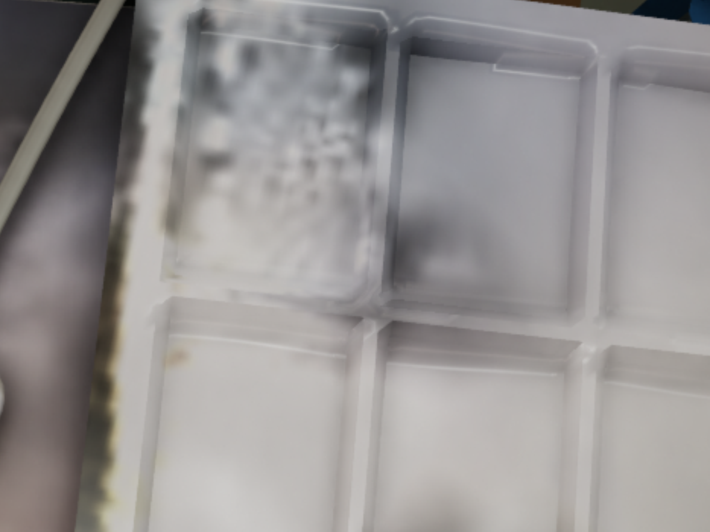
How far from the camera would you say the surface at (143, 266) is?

0.514 meters

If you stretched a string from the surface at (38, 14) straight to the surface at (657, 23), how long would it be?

0.198 meters

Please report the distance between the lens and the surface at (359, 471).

0.504 meters

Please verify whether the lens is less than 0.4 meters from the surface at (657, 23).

no

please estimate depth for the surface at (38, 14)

0.552 meters

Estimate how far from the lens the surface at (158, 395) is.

0.510 meters

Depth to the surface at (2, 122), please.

0.541 meters

